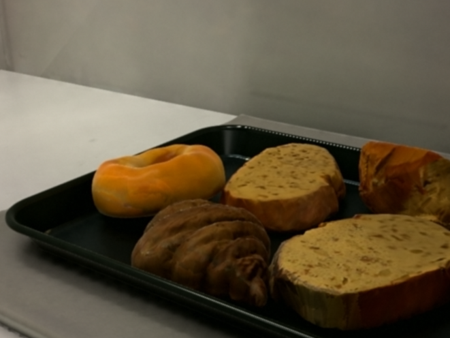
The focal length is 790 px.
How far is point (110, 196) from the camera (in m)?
0.496
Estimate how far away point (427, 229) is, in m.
0.447
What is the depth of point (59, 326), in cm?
41.5
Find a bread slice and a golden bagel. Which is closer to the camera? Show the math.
Bread slice: at (382, 250), depth ≈ 42.3 cm
Golden bagel: at (170, 183), depth ≈ 49.0 cm
Compare the depths: 42.3 < 49.0
Answer: bread slice
